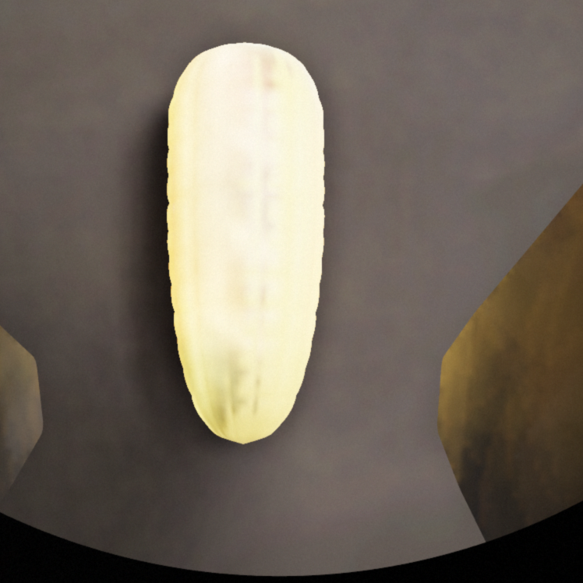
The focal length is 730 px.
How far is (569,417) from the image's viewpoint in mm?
62

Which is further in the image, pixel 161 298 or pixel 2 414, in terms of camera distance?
pixel 161 298

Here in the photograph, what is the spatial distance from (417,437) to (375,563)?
0.098 feet

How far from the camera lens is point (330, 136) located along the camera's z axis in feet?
0.577

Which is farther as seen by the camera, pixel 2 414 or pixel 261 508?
pixel 261 508

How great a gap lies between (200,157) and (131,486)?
0.260 ft

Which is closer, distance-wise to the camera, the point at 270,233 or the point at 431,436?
the point at 270,233

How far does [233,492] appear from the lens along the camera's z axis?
0.558ft

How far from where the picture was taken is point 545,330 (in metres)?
0.066

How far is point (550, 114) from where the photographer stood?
0.580 feet

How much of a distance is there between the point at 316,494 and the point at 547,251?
0.118 metres

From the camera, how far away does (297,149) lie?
0.474 ft

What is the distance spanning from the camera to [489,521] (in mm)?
83

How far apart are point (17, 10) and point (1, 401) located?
0.126 m

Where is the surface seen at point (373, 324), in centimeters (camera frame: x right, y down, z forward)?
(1.9, 0.8, 17.3)

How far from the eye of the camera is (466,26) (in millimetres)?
178

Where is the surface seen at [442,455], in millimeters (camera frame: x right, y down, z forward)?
(35, 38, 171)
